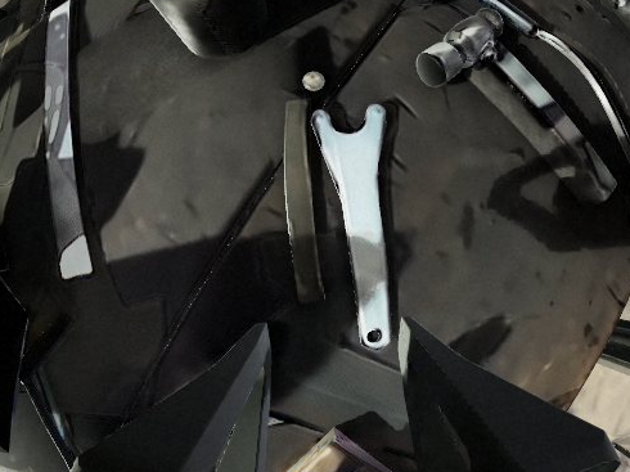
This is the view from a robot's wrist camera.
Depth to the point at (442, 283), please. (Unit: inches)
8.1 in

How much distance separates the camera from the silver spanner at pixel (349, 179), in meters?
0.203 m

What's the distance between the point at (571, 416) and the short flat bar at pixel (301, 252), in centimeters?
16.4 cm

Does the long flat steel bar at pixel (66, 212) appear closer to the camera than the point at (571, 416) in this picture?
no

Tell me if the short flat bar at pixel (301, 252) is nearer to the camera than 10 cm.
no

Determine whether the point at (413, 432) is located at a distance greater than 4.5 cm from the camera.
yes

